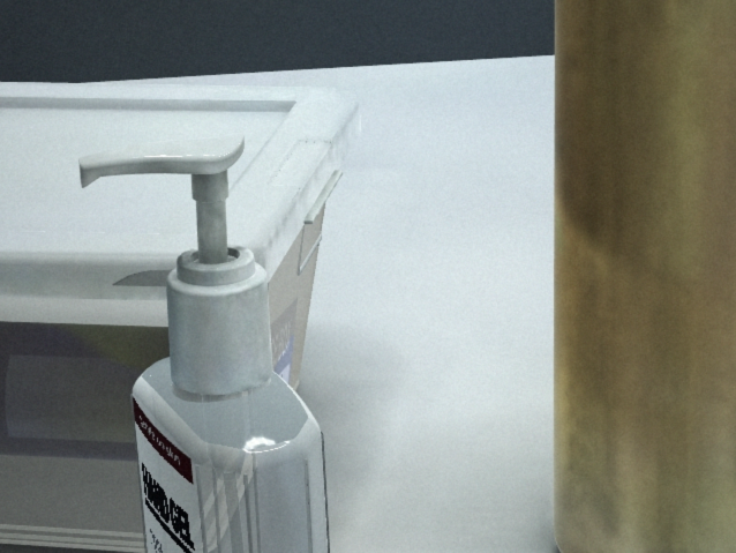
**Question:** what depth is the point at (180, 38) at
Tell me briefly.
**Answer:** It's 224.5 cm away.

**Question:** Is the soap dispenser at (212, 460) or is the point at (408, 131) the farther one from the camera? Tell me briefly.
**Answer:** The point at (408, 131) is farther.

**Question:** Camera distance of the point at (415, 165)? Tell me briefly.
**Answer:** Looks like 103.5 cm.

**Question:** At what distance from the camera does the point at (256, 51) appear? Tell me briefly.
**Answer:** About 225.7 cm.

**Question:** Which is nearer to the camera, would you say: the point at (368, 209) or the point at (450, 46)? Tell me briefly.
**Answer:** Going with the point at (368, 209).

